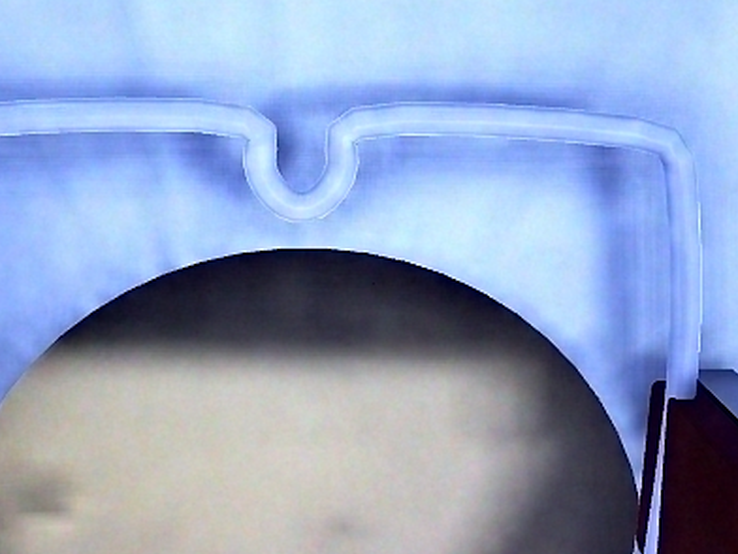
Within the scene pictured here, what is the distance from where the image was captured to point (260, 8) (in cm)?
7.7

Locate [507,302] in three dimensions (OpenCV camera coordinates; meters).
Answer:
(0.011, 0.002, 0.083)

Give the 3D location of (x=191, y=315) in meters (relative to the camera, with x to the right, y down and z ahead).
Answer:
(-0.019, 0.004, 0.106)

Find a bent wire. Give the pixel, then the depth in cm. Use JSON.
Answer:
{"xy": [689, 257], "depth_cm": 7.6}

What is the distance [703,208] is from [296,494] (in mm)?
54

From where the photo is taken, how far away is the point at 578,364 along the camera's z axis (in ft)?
0.276

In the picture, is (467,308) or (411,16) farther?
(467,308)

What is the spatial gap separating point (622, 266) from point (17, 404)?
0.064 metres

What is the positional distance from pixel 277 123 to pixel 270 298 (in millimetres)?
31

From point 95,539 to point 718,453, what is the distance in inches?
2.77

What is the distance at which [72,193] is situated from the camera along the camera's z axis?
7.9 centimetres

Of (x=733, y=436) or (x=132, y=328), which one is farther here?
(x=132, y=328)

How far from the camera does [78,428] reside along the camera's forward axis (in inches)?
4.26

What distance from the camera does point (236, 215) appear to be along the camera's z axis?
8.0cm

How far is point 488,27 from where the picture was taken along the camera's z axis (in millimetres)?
78

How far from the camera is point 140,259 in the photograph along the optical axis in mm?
80

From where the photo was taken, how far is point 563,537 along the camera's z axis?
0.114 m
